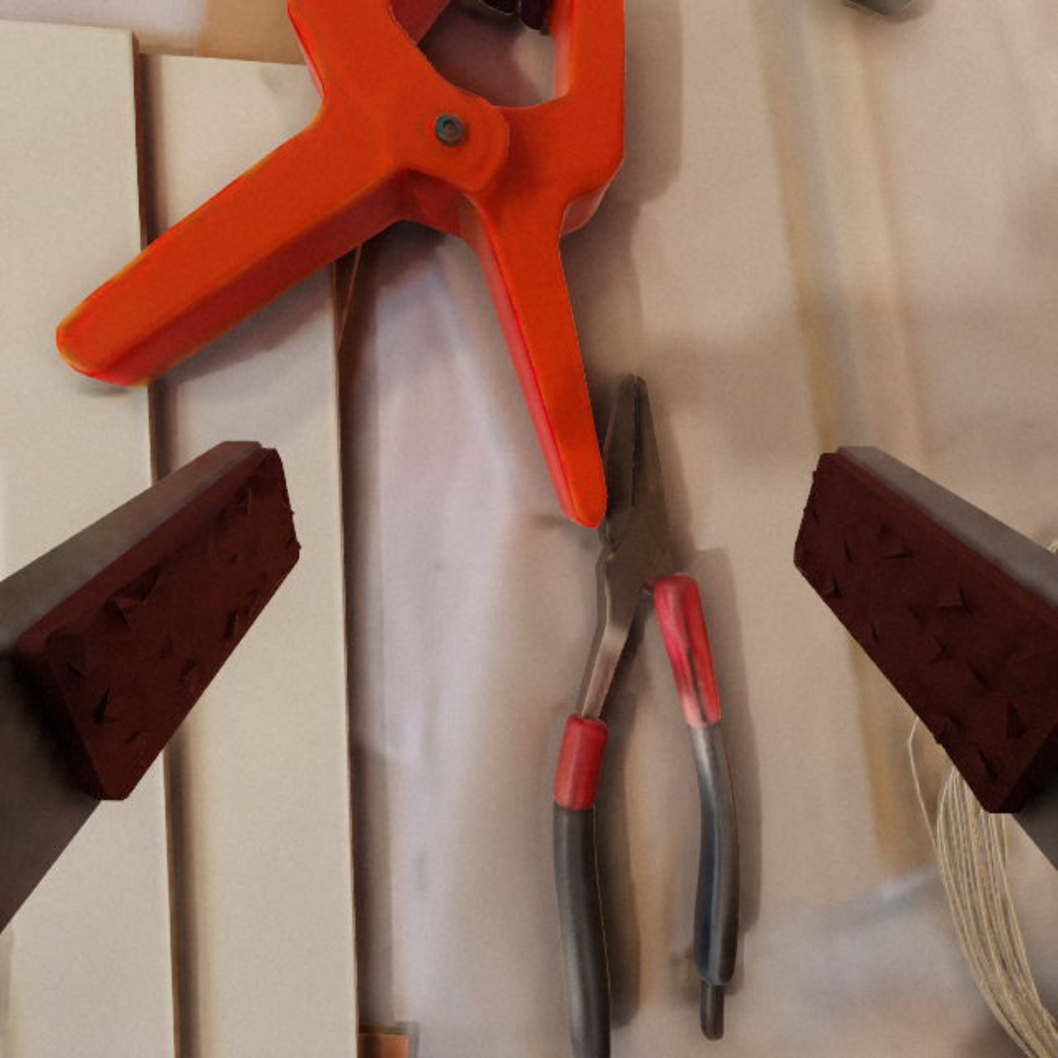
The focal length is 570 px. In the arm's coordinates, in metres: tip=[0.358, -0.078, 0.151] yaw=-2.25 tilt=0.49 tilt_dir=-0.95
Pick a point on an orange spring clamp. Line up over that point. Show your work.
Orange spring clamp: at (326, 172)
Spot straight below the gripper: (500, 514)
Error right in the image ≈ -0.040 m
Error up in the image ≈ 0.070 m
Image right, in the arm's axes = (cos(yaw), sin(yaw)) = (cos(-2.25), sin(-2.25)) = (-0.628, -0.778)
Image up, in the arm's axes = (-sin(yaw), cos(yaw)) = (0.778, -0.628)
Move = error right × image right + error up × image up = -0.040 × (-0.628, -0.778) + 0.070 × (0.778, -0.628) = (0.080, -0.013) m
Target = tip + move = (0.358, -0.078) + (0.080, -0.013) = (0.438, -0.091) m
Length of the move = √(0.080² + (-0.013)²) = 0.081 m
Lined up already (within 0.02 m)? 0.081 ≥ 0.02, so no
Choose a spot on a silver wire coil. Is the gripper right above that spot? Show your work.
Silver wire coil: at (967, 830)
Spot straight below the gripper: (500, 514)
Error right in the image ≈ 0.134 m
Error up in the image ≈ -0.090 m
Image right, in the arm's axes = (cos(yaw), sin(yaw)) = (cos(-2.25), sin(-2.25)) = (-0.628, -0.778)
Image up, in the arm's axes = (-sin(yaw), cos(yaw)) = (0.778, -0.628)
Move = error right × image right + error up × image up = 0.134 × (-0.628, -0.778) + (-0.090) × (0.778, -0.628) = (-0.154, -0.048) m
Target = tip + move = (0.358, -0.078) + (-0.154, -0.048) = (0.204, -0.126) m
Length of the move = √((-0.154)² + (-0.048)²) = 0.161 m
Lined up (within 0.02 m)? 0.161 ≥ 0.02, so no
